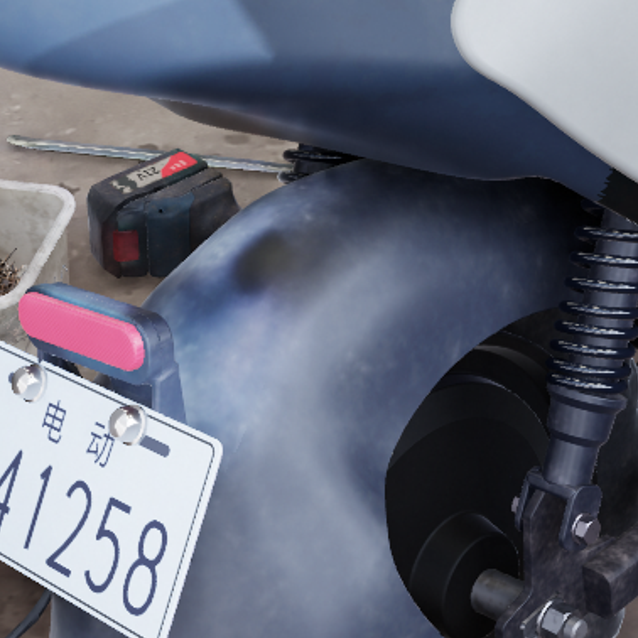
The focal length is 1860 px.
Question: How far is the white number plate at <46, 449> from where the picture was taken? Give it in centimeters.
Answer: approximately 84.8 cm

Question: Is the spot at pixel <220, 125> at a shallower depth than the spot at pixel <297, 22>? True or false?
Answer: false

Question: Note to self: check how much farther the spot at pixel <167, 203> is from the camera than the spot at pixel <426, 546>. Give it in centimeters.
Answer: approximately 60.6 cm

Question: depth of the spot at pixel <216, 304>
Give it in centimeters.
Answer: approximately 85.2 cm

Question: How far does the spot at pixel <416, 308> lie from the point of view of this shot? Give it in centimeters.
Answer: approximately 87.4 cm

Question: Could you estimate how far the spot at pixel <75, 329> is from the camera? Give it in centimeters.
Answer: approximately 81.8 cm

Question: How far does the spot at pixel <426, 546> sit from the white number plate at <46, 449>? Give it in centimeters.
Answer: approximately 21.7 cm

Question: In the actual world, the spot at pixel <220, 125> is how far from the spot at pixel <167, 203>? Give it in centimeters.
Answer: approximately 61.0 cm

